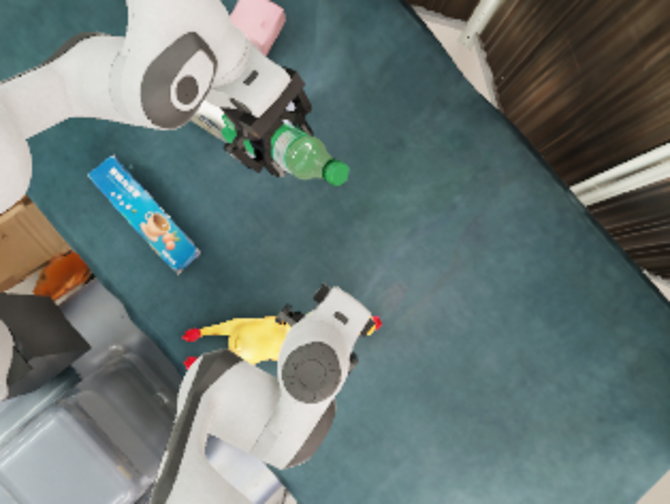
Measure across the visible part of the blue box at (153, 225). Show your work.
Physical span ≈ 21.4 cm
Edges: (100, 166), (189, 264)
Apparent span = √((189 - 100)² + (264 - 166)²) = 132 px
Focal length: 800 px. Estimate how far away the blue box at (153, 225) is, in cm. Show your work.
Distance = focal length × physical span / apparent span = 800 × 21.4 / 132 = 129.7 cm
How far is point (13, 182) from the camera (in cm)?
71.9
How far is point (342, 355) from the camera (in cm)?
94.4
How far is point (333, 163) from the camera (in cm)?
106.2
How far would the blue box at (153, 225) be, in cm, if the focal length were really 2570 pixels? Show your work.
Distance = focal length × physical span / apparent span = 2570 × 21.4 / 132 = 416.7 cm
